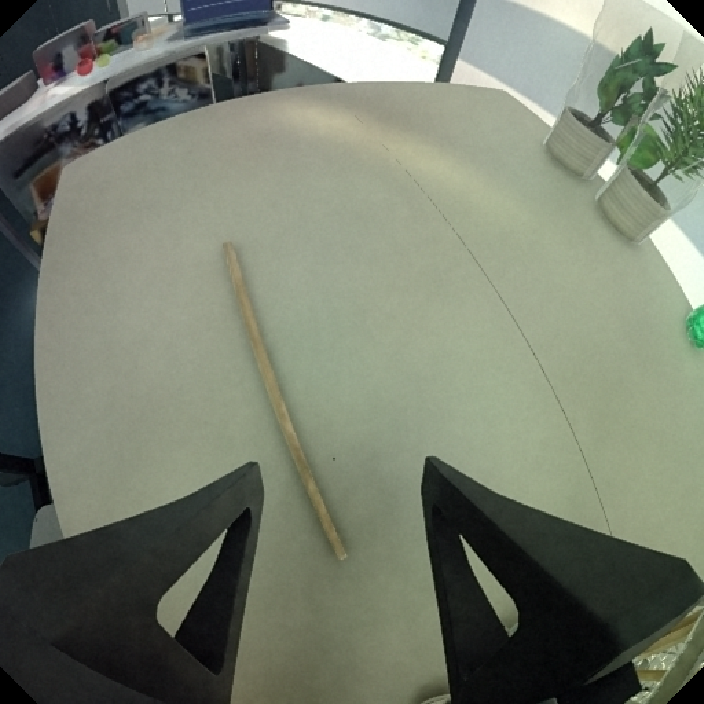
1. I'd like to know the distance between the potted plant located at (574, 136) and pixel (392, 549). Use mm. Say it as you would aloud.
Five hundred thirty-two millimetres
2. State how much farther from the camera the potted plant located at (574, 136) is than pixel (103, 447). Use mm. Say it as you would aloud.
One hundred thirty-seven millimetres
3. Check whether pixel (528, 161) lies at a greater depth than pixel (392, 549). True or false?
True
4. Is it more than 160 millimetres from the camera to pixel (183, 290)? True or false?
True
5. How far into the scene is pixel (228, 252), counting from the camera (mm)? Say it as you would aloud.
Two hundred thirty millimetres
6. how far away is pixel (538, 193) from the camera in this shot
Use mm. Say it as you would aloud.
Three hundred twenty-two millimetres
